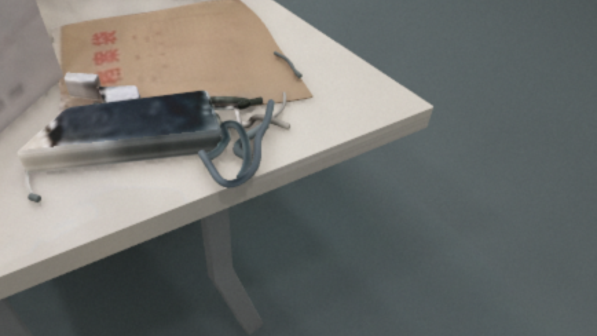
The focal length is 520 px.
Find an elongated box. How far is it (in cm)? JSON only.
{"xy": [52, 146], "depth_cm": 66.3}
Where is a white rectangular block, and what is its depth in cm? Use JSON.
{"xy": [81, 80], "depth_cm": 76.0}
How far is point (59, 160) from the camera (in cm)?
67.6
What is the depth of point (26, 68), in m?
0.75
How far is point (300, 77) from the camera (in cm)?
80.0
